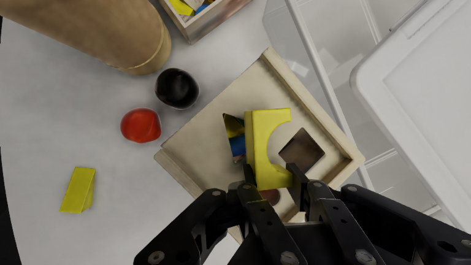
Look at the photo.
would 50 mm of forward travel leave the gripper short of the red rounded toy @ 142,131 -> Yep.
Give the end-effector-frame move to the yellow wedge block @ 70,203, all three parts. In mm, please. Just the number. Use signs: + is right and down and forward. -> (-262, +93, +104)
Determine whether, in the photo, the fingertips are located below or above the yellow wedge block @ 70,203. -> Above.
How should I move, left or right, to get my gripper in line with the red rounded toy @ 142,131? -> left
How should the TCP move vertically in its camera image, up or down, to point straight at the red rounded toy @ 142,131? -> up
